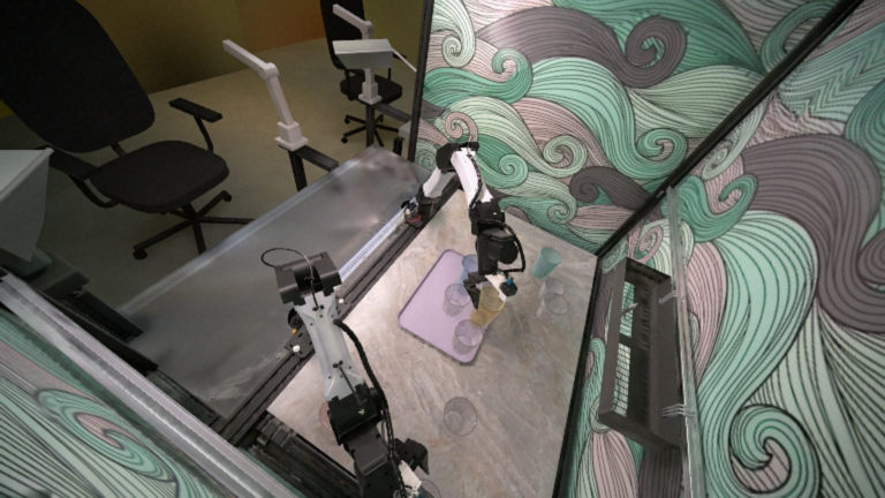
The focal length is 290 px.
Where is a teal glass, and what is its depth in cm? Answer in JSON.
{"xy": [541, 271], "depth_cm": 109.3}
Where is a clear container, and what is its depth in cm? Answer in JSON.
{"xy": [463, 417], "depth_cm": 76.2}
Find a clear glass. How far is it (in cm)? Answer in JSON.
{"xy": [454, 308], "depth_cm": 89.4}
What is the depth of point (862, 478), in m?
0.300
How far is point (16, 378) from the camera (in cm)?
25.8
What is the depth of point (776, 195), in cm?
59.0
